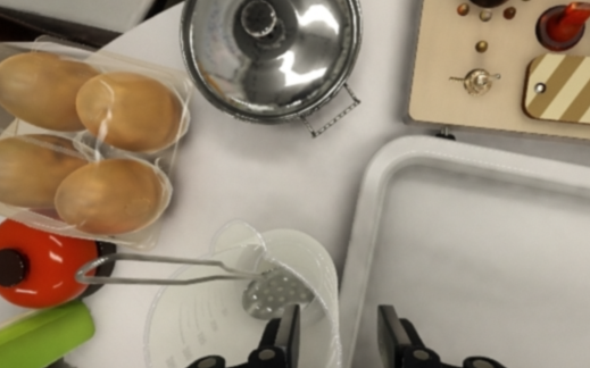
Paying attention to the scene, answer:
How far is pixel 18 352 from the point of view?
20.4 cm

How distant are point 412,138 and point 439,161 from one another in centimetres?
2.1

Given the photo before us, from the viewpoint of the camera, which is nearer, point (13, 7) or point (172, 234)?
point (172, 234)

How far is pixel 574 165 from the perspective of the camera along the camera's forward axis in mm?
151

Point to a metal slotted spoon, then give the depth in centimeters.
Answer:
(273, 304), 21.2 centimeters

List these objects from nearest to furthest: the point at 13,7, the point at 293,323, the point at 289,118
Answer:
the point at 293,323, the point at 289,118, the point at 13,7

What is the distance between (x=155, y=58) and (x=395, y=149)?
0.566 ft

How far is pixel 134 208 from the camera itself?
0.183 metres

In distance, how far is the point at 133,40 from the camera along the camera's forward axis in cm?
23.0

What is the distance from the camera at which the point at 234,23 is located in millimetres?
167

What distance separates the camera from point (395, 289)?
20.0 cm

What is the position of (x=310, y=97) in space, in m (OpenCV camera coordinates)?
(0.009, -0.046, 0.168)

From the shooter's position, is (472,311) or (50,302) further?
(50,302)

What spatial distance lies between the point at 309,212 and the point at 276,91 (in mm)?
83

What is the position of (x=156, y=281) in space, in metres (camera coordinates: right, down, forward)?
(-0.051, 0.036, 0.129)

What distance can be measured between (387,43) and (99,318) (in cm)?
27.4

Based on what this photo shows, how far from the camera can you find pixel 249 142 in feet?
0.715

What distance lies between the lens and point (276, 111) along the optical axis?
17.4 cm
